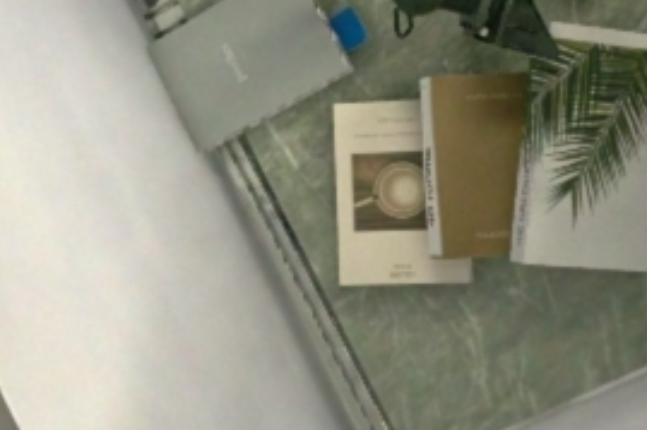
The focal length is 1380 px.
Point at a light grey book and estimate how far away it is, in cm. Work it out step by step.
Pixel: (220, 58)
Edges: (170, 100), (324, 14)
Apparent size = √((324 − 170)² + (100 − 14)²) = 176 px
True size ≈ 22.3 cm
Depth = focal length × true size / apparent size = 1380 × 22.3 / 176 = 174.9 cm
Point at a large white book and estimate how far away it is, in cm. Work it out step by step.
Pixel: (600, 130)
Edges: (583, 266), (606, 28)
Apparent size = √((606 − 583)² + (266 − 28)²) = 239 px
True size ≈ 26.7 cm
Depth = focal length × true size / apparent size = 1380 × 26.7 / 239 = 154.2 cm
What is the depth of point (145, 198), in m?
1.423
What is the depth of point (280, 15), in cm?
168.2
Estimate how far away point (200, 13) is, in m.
1.758
